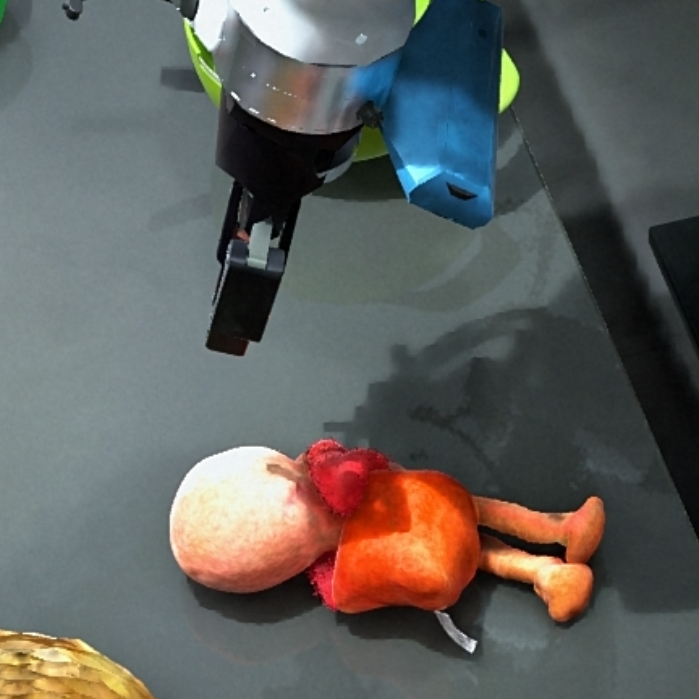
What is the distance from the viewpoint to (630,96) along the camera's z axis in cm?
295.3

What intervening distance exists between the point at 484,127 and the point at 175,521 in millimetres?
314

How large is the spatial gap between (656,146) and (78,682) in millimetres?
1665

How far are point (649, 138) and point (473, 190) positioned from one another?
1.734 meters

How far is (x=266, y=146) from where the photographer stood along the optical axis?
1226 mm

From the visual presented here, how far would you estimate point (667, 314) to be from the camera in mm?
2742

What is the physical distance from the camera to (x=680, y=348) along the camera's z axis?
2.712m

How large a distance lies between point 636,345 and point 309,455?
1.331m

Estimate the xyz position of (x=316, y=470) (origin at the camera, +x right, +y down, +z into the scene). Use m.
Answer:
(-0.018, 0.065, 1.394)

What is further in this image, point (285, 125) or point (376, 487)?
point (376, 487)

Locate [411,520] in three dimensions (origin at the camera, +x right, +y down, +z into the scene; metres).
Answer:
(0.033, 0.091, 1.376)

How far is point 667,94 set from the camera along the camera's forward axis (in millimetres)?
2951

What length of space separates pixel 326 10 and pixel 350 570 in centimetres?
36.1

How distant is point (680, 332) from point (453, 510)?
1362 millimetres

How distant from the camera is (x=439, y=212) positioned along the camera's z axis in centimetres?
121.2

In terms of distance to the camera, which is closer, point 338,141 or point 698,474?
point 338,141

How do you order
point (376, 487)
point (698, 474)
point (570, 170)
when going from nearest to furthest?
point (376, 487) → point (698, 474) → point (570, 170)

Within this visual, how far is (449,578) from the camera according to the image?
1.375 meters

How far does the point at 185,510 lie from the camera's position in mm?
1405

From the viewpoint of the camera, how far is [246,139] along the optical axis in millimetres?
1227

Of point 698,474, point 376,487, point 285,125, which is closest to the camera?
point 285,125

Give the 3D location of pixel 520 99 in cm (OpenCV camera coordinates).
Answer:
(19.6, -28.7, 296.0)
